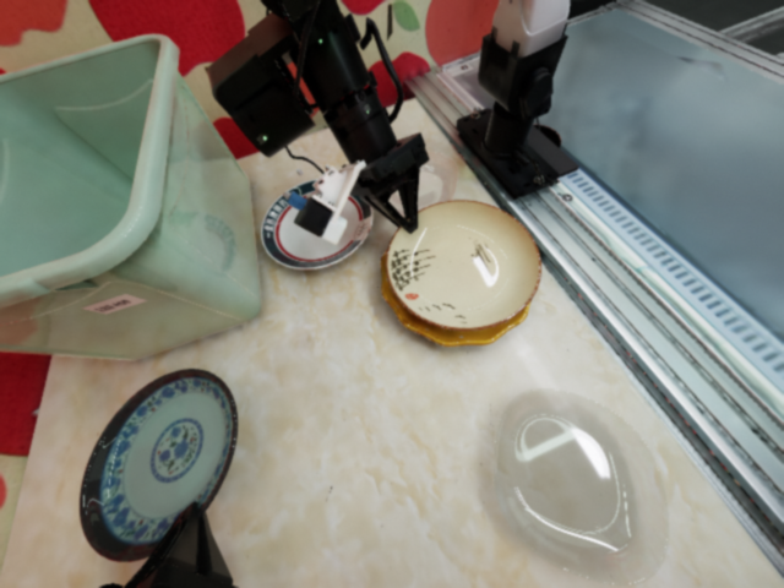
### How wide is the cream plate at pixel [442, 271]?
178 millimetres

